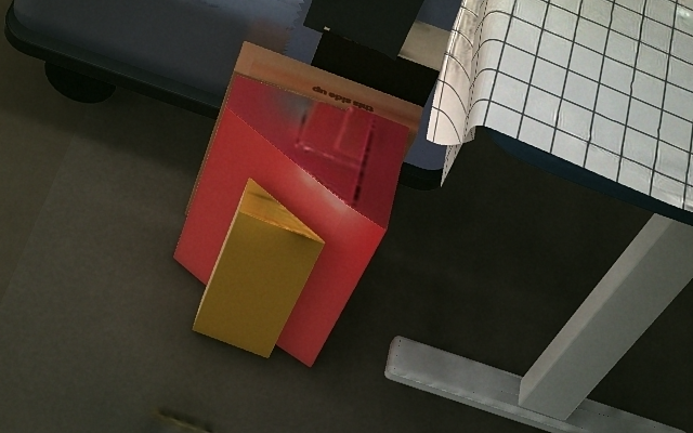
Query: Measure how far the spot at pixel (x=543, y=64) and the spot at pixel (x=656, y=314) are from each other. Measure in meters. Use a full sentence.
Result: A straight line from the spot at pixel (x=543, y=64) to the spot at pixel (x=656, y=314) would be 0.51m long.
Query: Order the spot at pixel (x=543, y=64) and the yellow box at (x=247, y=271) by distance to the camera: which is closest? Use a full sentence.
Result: Comparing the spot at pixel (x=543, y=64) with the yellow box at (x=247, y=271), the nearer to the camera is the spot at pixel (x=543, y=64).
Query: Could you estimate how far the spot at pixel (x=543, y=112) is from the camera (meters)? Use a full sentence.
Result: The distance between the lens and the spot at pixel (x=543, y=112) is 1.45m.
